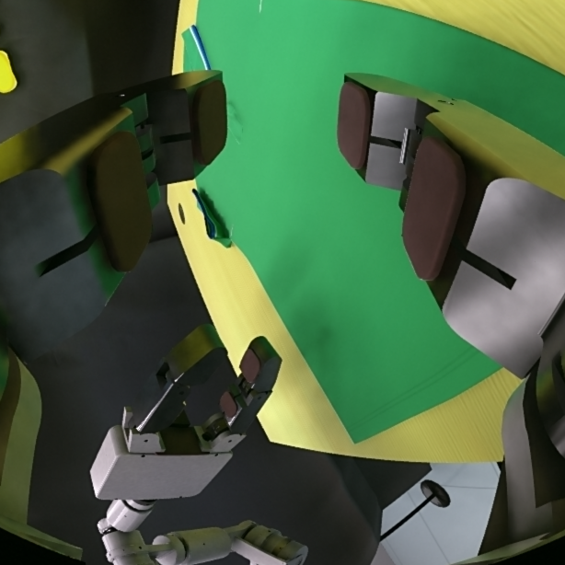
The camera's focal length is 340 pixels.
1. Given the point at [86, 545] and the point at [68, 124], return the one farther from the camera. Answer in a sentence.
The point at [86, 545] is more distant.
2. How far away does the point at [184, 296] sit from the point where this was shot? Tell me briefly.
Around 114.7 centimetres.
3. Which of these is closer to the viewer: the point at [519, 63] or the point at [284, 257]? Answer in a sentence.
Pretty sure it's the point at [519, 63].
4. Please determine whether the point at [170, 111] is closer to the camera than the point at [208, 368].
Yes.
